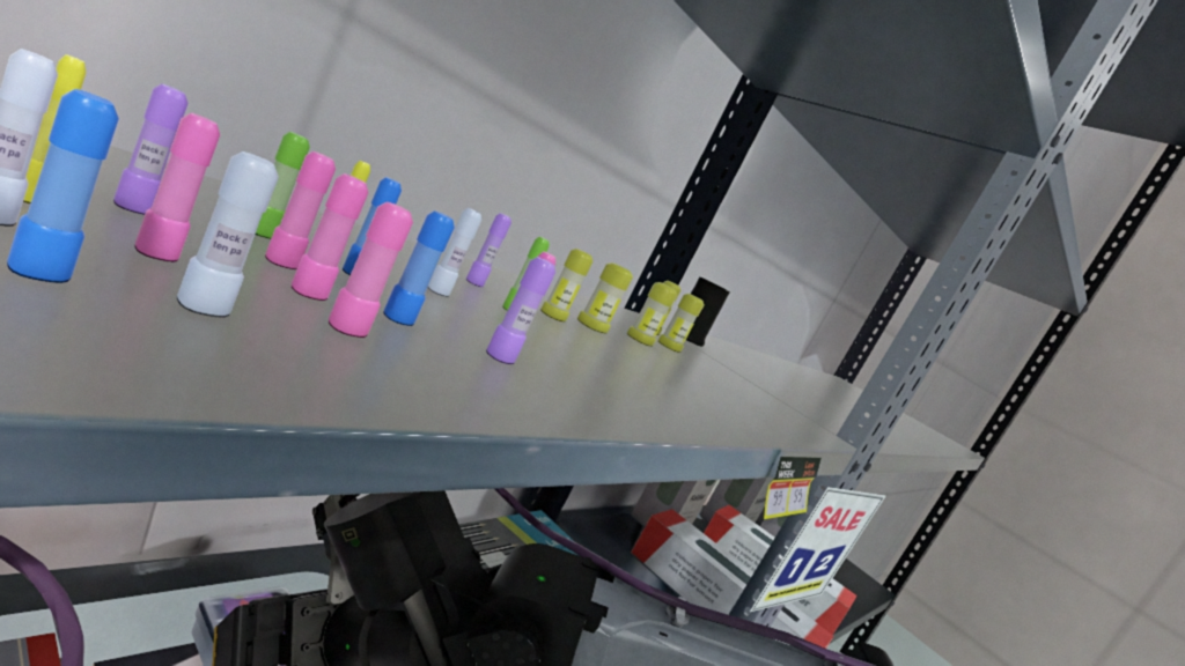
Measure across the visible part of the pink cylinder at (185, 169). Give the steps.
Real span ≈ 7.1 cm
Edges: (154, 258), (204, 118)
Span in pixels = sqrt((204 - 154)^2 + (258 - 118)^2) = 149 px
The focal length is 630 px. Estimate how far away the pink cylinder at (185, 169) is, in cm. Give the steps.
Depth = focal length * real span / span in pixels = 630 * 7.1 / 149 = 30.0 cm
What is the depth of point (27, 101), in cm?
24.8
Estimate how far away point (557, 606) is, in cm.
36.4
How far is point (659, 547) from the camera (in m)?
1.062
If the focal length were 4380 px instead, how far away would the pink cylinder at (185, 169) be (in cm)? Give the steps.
Depth = focal length * real span / span in pixels = 4380 * 7.1 / 149 = 208.7 cm
